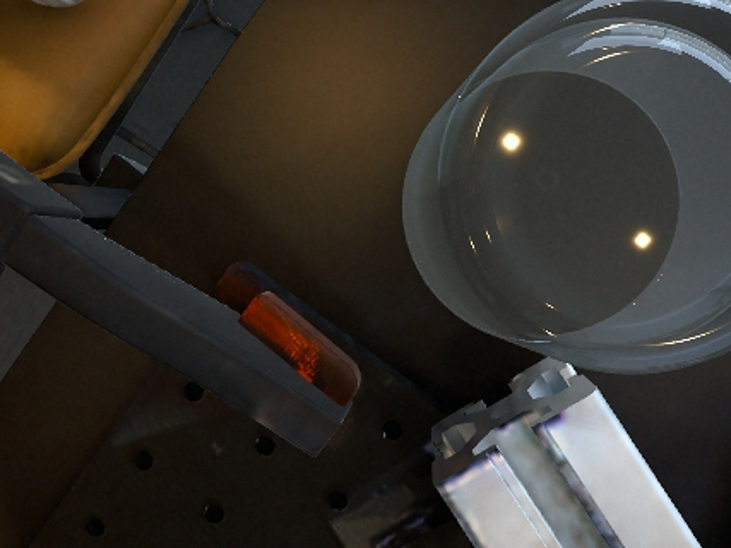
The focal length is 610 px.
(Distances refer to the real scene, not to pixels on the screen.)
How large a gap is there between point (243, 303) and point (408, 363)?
0.163ft

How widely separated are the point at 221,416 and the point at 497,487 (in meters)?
0.083

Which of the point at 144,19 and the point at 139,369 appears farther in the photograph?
the point at 144,19

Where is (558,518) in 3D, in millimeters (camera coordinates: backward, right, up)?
(-137, 43, -55)

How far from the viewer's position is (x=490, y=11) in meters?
0.167

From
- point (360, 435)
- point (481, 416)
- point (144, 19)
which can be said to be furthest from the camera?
point (144, 19)

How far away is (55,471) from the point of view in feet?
0.615

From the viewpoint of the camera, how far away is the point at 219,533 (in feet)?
0.576

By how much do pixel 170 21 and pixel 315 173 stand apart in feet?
0.555

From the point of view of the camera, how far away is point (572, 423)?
12.3cm

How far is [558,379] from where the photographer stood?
152 mm

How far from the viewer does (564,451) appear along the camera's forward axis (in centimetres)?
12.4

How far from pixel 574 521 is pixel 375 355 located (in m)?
0.067

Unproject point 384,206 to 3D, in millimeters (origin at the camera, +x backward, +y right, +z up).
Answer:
(-173, 5, 19)

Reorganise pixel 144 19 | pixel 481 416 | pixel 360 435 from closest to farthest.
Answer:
pixel 481 416 → pixel 360 435 → pixel 144 19

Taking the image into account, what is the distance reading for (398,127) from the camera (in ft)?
0.563

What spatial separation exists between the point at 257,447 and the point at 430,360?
5.5 cm

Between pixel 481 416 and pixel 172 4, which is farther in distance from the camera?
pixel 172 4

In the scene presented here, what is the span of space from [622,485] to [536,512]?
0.018 meters

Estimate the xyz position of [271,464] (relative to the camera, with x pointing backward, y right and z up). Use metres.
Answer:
(-0.173, -0.027, -0.054)

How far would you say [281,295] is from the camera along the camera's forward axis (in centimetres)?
16.9

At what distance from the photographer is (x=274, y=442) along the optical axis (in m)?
0.172
